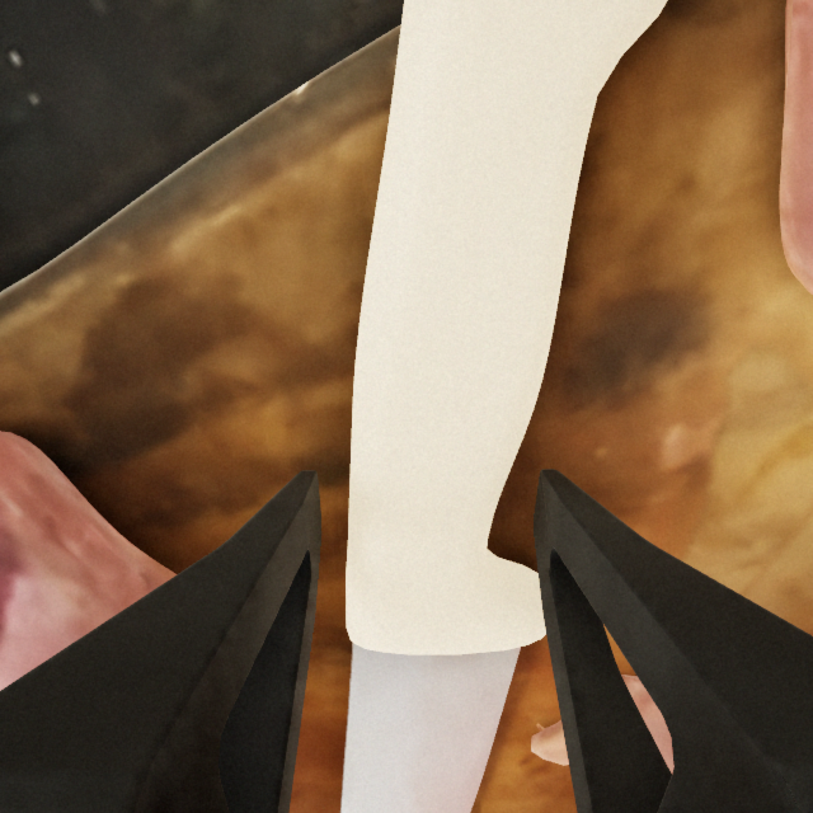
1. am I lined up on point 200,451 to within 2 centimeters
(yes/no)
no
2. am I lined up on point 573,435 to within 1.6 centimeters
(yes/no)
no
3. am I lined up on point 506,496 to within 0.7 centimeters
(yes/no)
no
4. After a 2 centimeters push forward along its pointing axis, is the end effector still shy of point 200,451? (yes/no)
no
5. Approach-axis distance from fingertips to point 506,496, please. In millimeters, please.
about 8 millimeters
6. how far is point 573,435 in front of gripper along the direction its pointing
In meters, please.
about 0.008 meters
